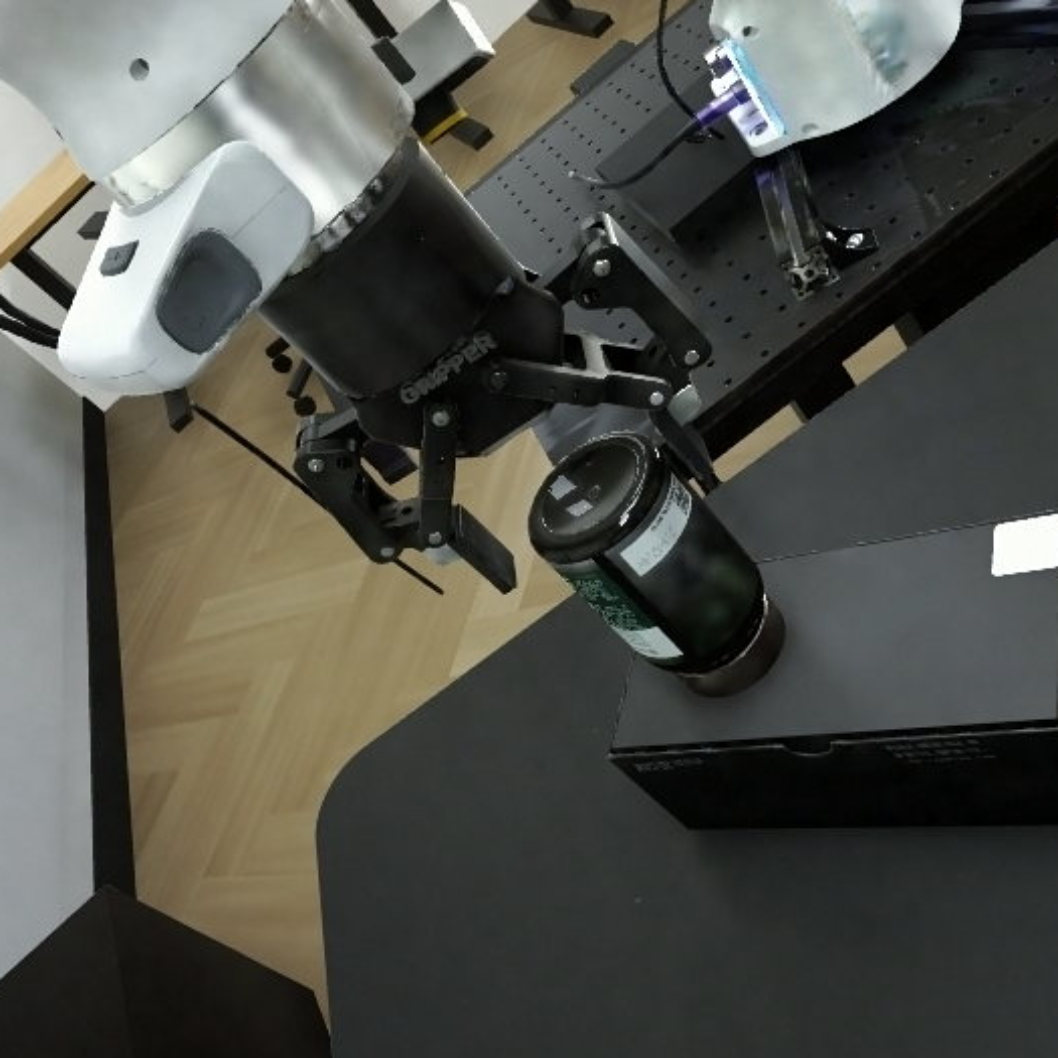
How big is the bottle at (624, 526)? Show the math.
Physical size ≈ 10.5 cm
Opposite edges: (560, 462), (741, 643)
Apparent size = √((741 − 560)² + (643 − 462)²) = 256 px
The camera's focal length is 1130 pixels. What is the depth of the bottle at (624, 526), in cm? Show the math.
Distance from the camera = focal length × physical size / apparent size = 1130 × 10.5 / 256 = 46.3 cm
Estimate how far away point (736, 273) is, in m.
0.825
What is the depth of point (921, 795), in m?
0.463
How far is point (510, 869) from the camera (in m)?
0.617
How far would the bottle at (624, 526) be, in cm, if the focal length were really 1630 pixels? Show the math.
Distance from the camera = focal length × physical size / apparent size = 1630 × 10.5 / 256 = 66.9 cm
